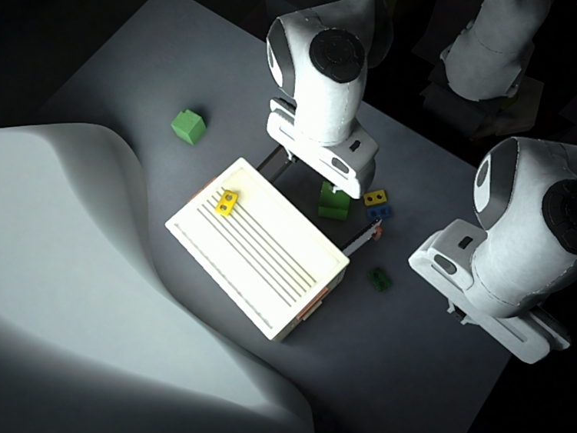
> Give me the range from the camera to point (x=386, y=84). Tell me briefly.
That's 63.6 in.
> Give me the range from the camera to the green cube at (x=195, y=126). Tell me briefly.
That's 37.6 in.
> Give me the range from the camera to point (x=474, y=383). Tell me briefly.
That's 31.9 in.
